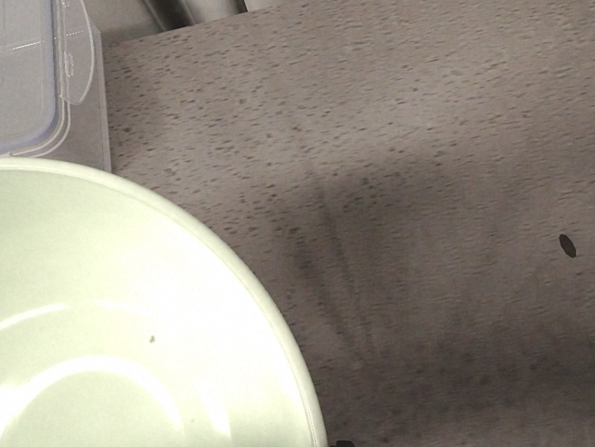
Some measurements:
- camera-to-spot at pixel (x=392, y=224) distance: 32.3 centimeters.
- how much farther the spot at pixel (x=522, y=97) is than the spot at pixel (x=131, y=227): 19.2 centimeters.
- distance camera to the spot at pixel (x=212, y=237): 11.8 centimeters.
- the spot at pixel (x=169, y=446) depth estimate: 16.1 centimeters.
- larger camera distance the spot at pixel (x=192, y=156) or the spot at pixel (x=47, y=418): The spot at pixel (x=192, y=156).
